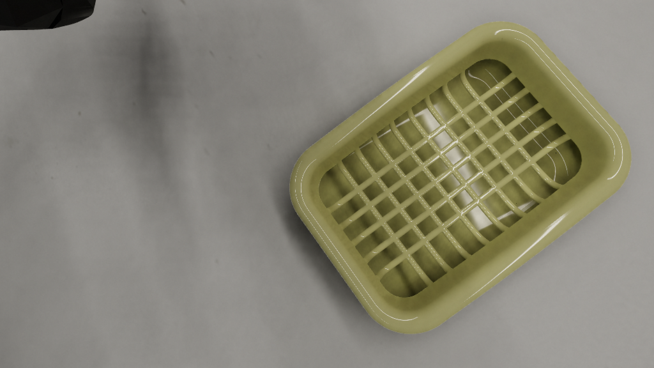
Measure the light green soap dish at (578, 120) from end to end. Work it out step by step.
True size ~ 12.1 cm
Endpoints: (334, 267), (580, 82)
Apparent size = sqrt((580 - 334)**2 + (267 - 82)**2) = 308 px
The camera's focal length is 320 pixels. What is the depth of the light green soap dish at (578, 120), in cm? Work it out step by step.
Distance from the camera = focal length * true size / apparent size = 320 * 12.1 / 308 = 12.6 cm
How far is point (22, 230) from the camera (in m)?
0.167
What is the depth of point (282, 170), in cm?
16.3
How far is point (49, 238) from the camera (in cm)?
16.6
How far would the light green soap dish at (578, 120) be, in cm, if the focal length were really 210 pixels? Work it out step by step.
Distance from the camera = focal length * true size / apparent size = 210 * 12.1 / 308 = 8.2 cm
